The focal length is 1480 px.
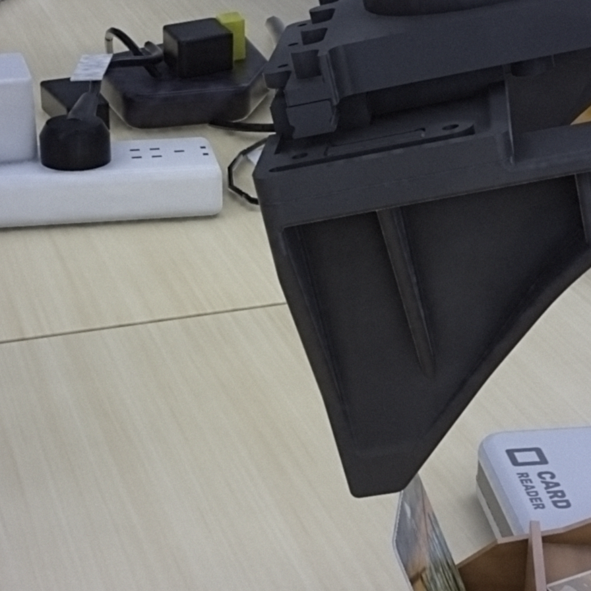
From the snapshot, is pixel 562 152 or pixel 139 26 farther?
pixel 139 26

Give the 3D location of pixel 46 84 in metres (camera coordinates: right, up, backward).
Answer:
(-0.163, 0.138, -0.970)

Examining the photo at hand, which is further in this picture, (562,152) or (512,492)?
(512,492)

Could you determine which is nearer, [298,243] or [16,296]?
[298,243]

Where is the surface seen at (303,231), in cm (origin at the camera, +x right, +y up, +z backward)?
(0.2, 1.3, -30.4)

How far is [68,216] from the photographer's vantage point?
788mm

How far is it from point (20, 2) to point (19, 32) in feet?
0.339

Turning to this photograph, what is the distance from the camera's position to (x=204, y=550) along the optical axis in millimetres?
514

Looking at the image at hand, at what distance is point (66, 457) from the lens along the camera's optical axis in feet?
1.876

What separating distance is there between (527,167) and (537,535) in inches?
6.45

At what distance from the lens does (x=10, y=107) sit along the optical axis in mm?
785

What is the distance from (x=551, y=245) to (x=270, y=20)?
2.883 ft

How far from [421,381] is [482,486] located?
0.225m

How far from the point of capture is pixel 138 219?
0.804 m

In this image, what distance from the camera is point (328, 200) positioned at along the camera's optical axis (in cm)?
28.3

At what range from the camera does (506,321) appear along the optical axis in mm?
308

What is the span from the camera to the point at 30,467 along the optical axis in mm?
565
